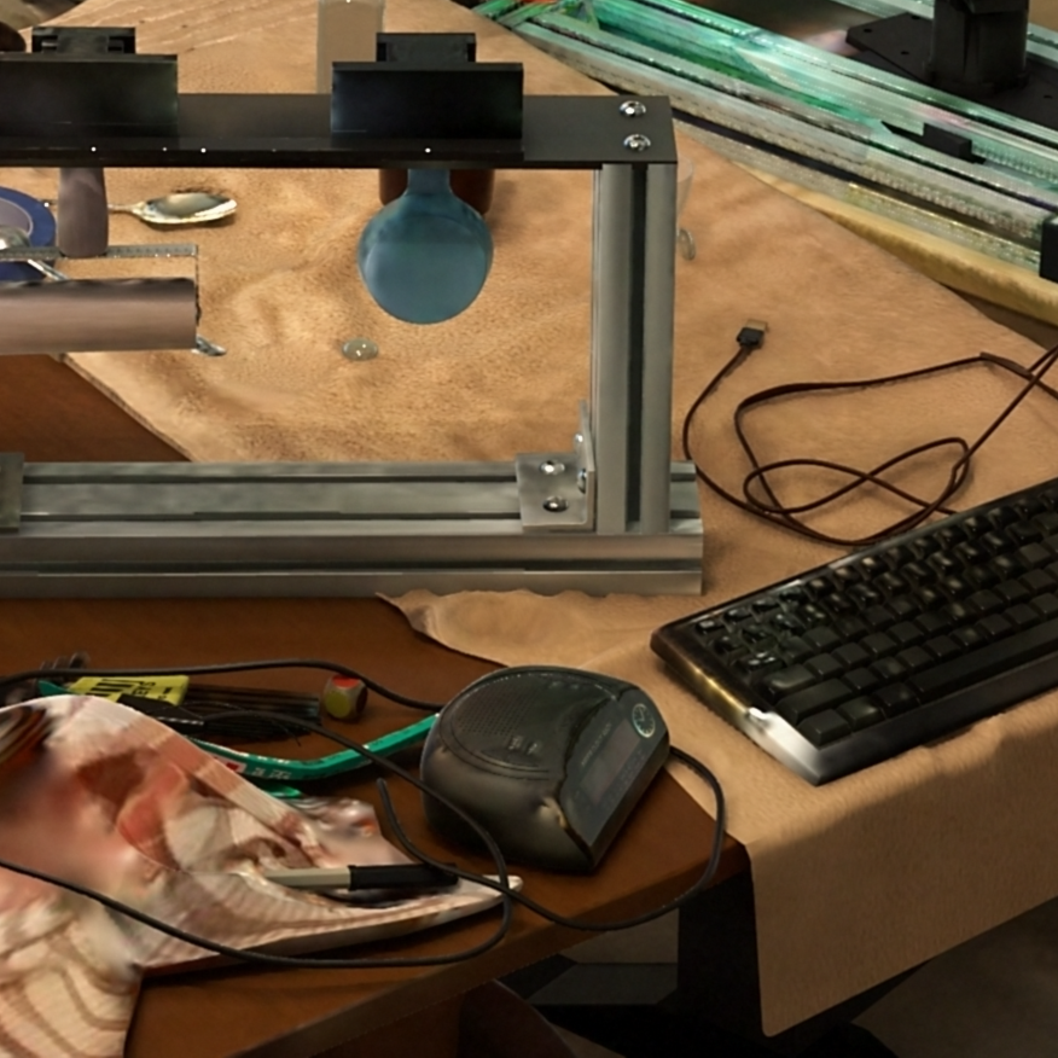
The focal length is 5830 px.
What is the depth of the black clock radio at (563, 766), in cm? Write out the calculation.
Real size ≈ 10.9 cm
Edge pixels: (456, 697), (631, 811)
Size in the image = √((631 − 456)² + (811 − 697)²) = 209 px
Depth = focal length × real size / size in the image = 5830 × 10.9 / 209 = 304.1 cm
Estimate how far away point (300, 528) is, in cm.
314.1
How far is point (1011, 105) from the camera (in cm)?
376.8
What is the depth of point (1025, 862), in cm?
309.7
